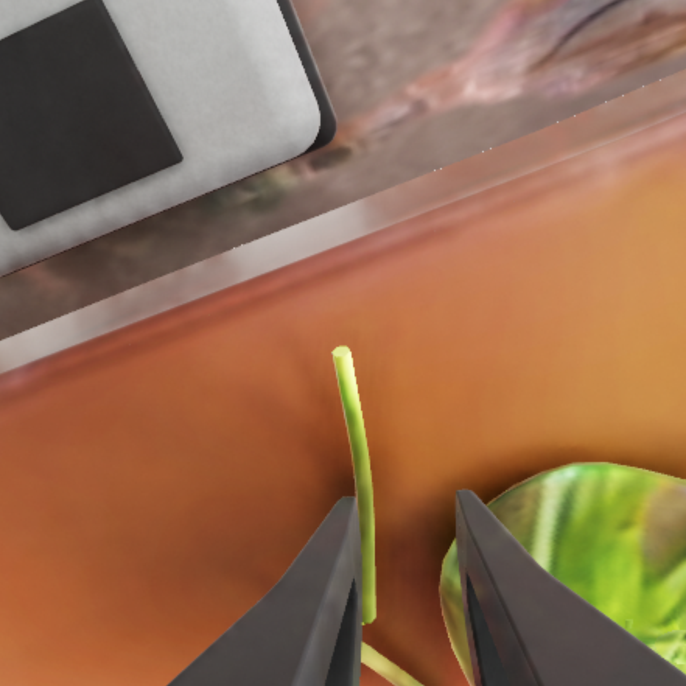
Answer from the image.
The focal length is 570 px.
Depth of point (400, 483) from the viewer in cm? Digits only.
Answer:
12.1
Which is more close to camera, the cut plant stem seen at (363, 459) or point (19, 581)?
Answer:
cut plant stem seen at (363, 459)
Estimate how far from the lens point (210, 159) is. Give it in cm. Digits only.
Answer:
58.2
